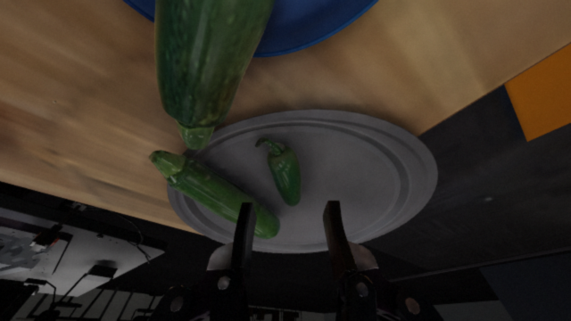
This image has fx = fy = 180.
<question>Let me know the depth of the glossy green vegetable at [289, 182].
A: 6.6in B: 9.4in</question>
<answer>A: 6.6in</answer>
<question>Of pixel [232, 18] and pixel [304, 28], which has the smaller depth?
A: pixel [304, 28] B: pixel [232, 18]</question>
<answer>B: pixel [232, 18]</answer>
<question>Depth of pixel [177, 5] from the viewer?
A: 2.4in B: 1.6in C: 5.6in D: 3.7in</question>
<answer>A: 2.4in</answer>
